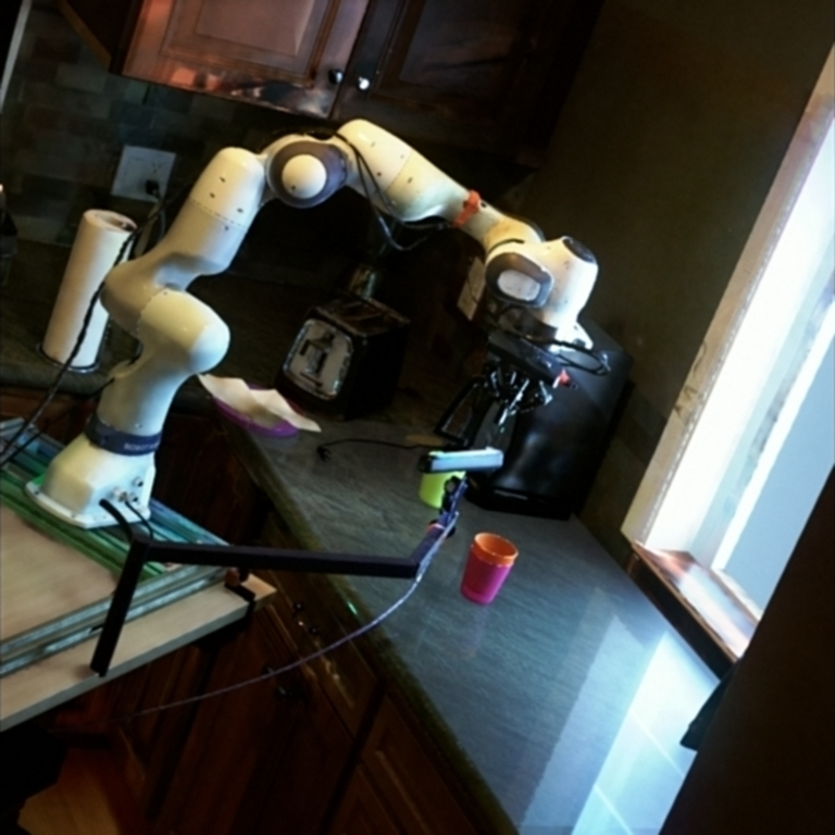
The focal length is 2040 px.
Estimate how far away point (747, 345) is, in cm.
360.4
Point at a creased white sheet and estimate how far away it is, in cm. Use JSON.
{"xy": [241, 401], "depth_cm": 383.8}
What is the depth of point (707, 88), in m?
3.762
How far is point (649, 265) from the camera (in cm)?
385.0
